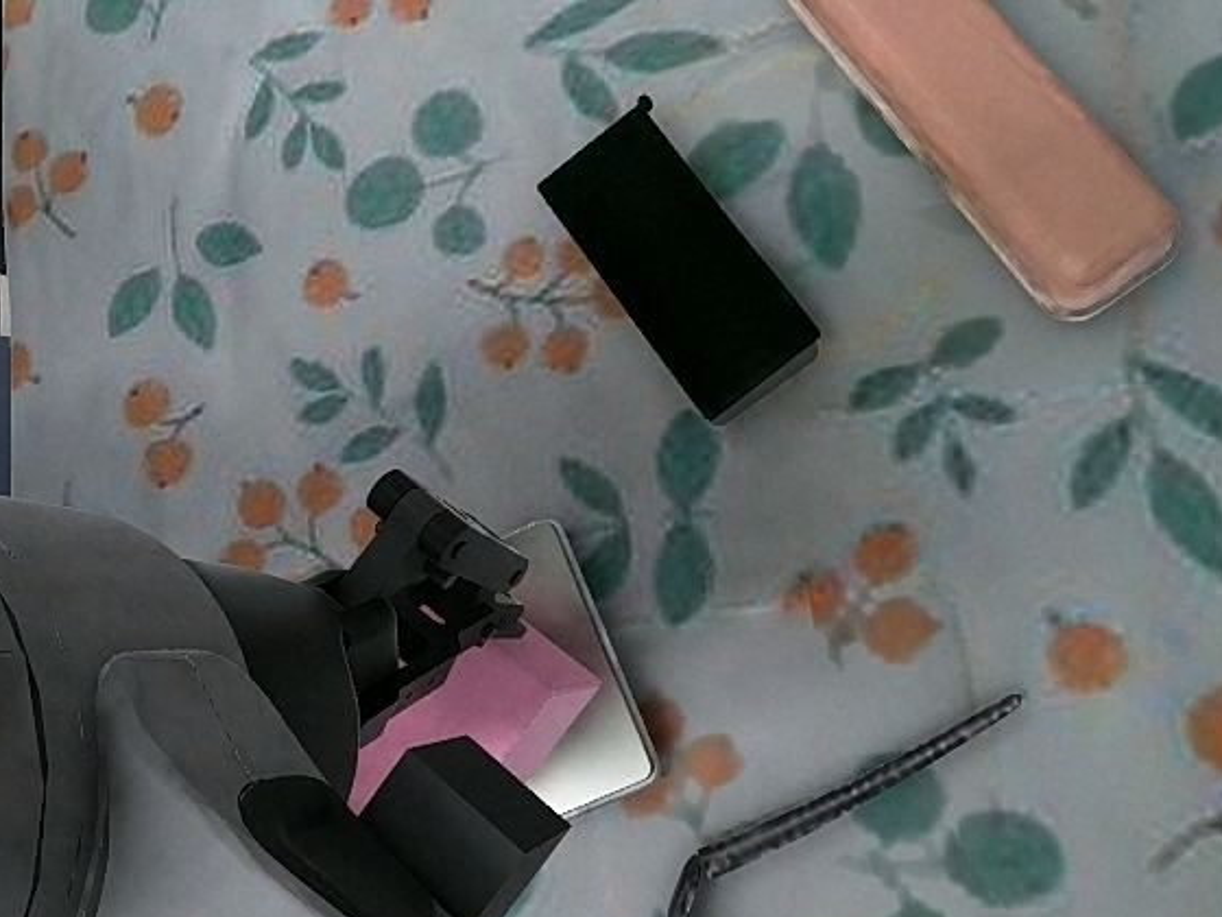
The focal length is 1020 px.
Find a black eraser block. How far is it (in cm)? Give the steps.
Location: (620, 206)
Endpoints: (591, 141), (773, 390)
Size in pixels = √((773 - 591)² + (390 - 141)²) = 308 px
Real size ≈ 11.5 cm
Distance = focal length · real size / size in pixels = 1020 · 11.5 / 308 = 38.1 cm
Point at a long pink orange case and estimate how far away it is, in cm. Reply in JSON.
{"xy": [1020, 149], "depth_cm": 34.2}
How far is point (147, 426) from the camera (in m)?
0.448
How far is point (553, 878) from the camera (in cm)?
37.8
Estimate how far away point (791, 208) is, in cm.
38.3
